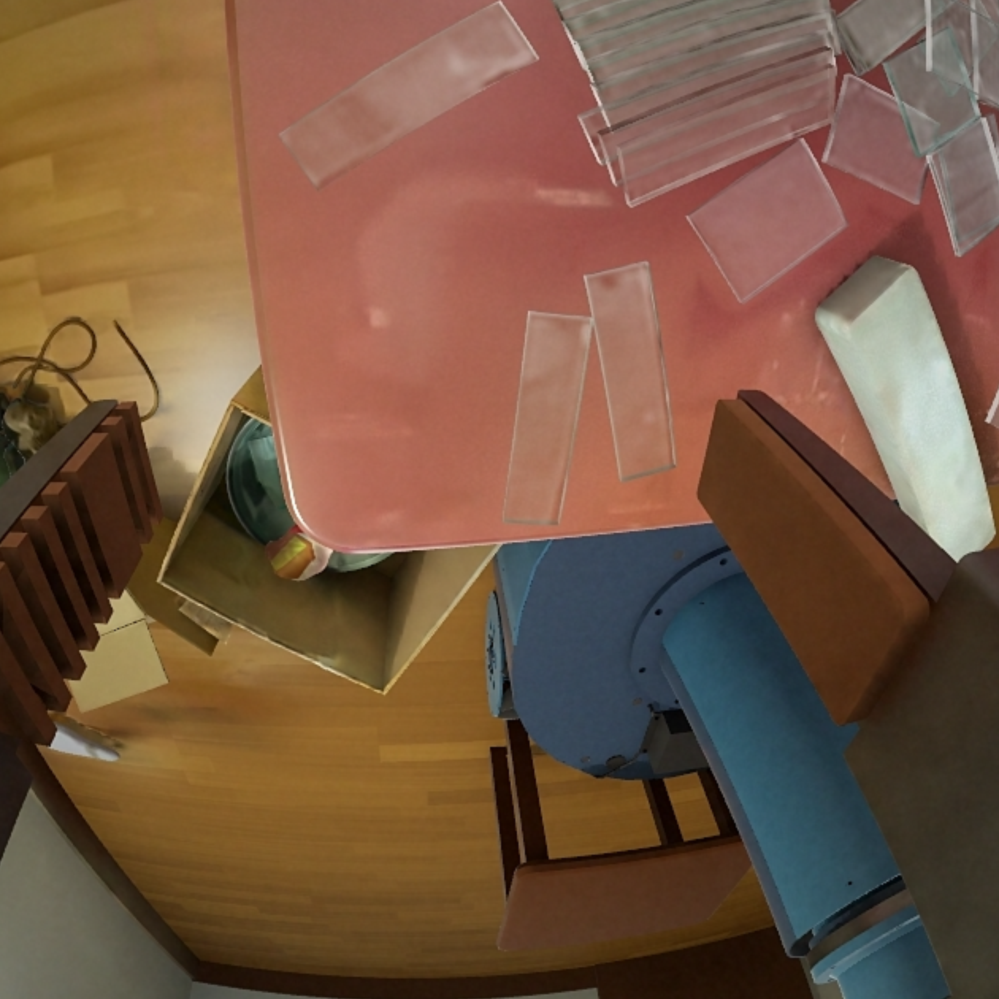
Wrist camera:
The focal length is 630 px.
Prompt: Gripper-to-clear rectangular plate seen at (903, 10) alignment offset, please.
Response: 20.5 centimeters to the right; 12.0 centimeters up.

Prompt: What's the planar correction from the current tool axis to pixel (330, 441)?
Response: 3.7 centimeters to the left; 8.4 centimeters down.

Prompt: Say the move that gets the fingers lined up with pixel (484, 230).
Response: 2.4 centimeters to the right; 0.0 centimeters up.

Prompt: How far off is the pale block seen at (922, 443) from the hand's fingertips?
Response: 27.7 centimeters.

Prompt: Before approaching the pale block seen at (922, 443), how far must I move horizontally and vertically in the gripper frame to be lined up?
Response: 23.2 centimeters to the right; 7.2 centimeters down.

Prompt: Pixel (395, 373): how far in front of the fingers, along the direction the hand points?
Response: 16.5 centimeters.

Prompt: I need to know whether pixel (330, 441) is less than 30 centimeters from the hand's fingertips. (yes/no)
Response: Yes.

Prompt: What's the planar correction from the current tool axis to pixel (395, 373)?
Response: 0.9 centimeters to the left; 5.5 centimeters down.

